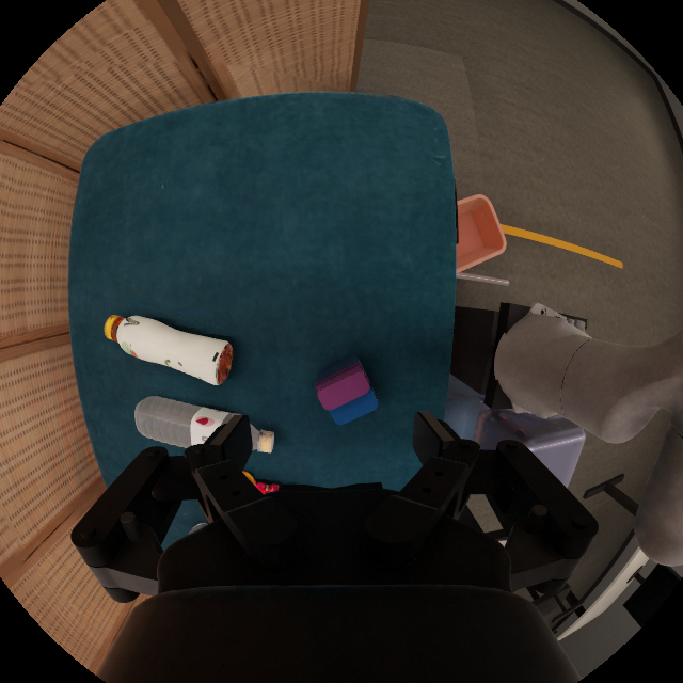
Operator: Up or down from the gripper's aim in the wrist cam: how far to the white bottle at [133, 339]? Use a full sentence.
Robot: In the tool frame, the white bottle at [133, 339]'s up/down displacement from the approach line is 2.4 cm up.
Operator: How far above or below the gripper's pointing line does the point at [282, 286] sit in the in-hand camera? Use a full sentence.
Robot: In the end effector frame, the vertical misalignment between the approach axis and the point at [282, 286] is 9.0 cm up.
Operator: What lateral offset do the fingertips have to make up to be aligned with the white bottle at [133, 339]? Use a full sentence.
Robot: The lateral offset of the white bottle at [133, 339] from the gripper fingertips is 28.2 cm left.
Operator: up or down in the picture so the gripper points at the point at [285, 165]
Use a full sentence.
Robot: In the wrist camera image, pointing straight at the point at [285, 165] requires the gripper to move up.
Operator: How far must the arm move sideways so the gripper is aligned with the purple block at [338, 387]? Use a full sentence.
Robot: Measured left/right from the fingertips, the purple block at [338, 387] sits 0.8 cm right.
